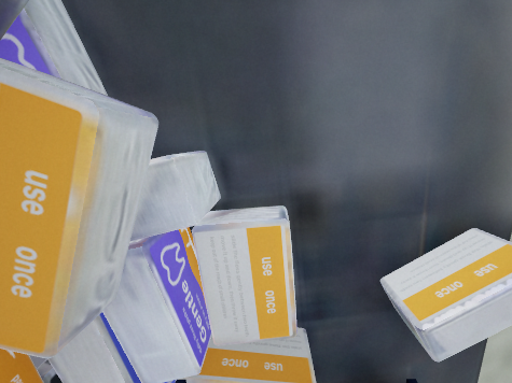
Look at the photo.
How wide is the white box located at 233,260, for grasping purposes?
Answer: about 5.6 cm
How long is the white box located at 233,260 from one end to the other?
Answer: about 8.9 cm
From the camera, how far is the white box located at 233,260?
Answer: about 14.0 cm
